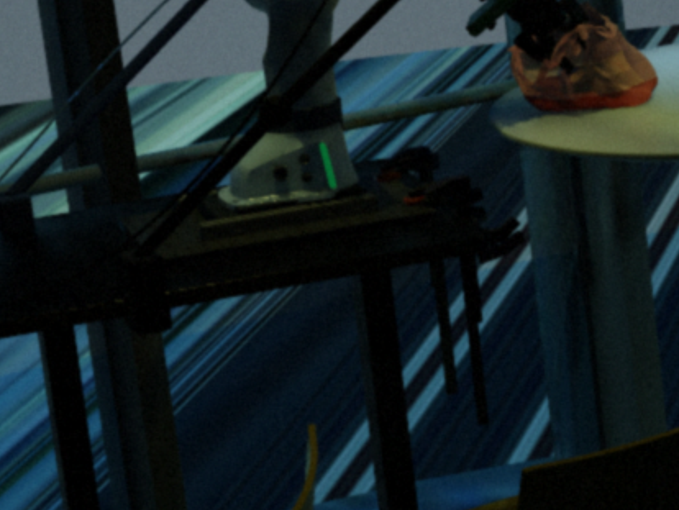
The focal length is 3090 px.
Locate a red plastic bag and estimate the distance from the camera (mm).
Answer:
(610, 56), 5062 mm

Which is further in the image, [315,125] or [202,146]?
[202,146]

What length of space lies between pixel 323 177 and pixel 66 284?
0.458 meters

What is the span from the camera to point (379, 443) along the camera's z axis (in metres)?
5.054

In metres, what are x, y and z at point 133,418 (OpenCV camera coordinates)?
(-0.394, 0.314, 5.917)

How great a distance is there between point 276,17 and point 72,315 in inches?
23.25

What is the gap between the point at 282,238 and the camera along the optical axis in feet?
15.701

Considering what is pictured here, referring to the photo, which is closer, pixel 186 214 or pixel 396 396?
pixel 186 214

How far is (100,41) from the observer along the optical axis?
565.7 centimetres

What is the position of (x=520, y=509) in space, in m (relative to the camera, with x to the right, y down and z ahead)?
(0.225, 0.315, 3.833)

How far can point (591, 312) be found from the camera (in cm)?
631.2

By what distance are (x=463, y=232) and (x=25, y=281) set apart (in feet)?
2.228

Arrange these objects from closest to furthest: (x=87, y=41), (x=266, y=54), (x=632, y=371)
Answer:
(x=266, y=54), (x=87, y=41), (x=632, y=371)

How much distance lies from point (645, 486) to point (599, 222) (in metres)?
2.326

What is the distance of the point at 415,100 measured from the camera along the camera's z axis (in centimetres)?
595.1

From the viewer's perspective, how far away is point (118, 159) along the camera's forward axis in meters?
5.716

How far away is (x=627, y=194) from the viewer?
19.922 feet

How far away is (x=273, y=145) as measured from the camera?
4.878 metres
